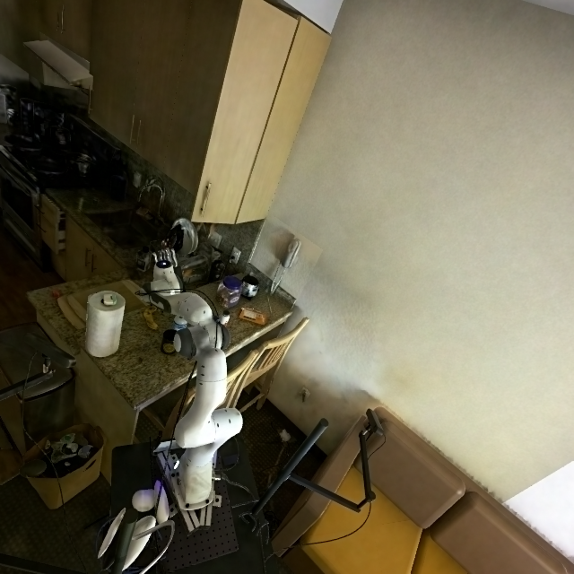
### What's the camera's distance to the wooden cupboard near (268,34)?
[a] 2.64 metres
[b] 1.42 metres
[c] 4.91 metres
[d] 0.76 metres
b

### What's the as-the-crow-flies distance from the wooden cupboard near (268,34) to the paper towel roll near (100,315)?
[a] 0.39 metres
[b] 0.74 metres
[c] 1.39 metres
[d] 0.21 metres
c

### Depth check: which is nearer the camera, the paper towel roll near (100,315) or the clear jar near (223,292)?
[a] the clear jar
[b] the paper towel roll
b

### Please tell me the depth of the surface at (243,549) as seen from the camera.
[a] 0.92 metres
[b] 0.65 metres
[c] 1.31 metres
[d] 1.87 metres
c

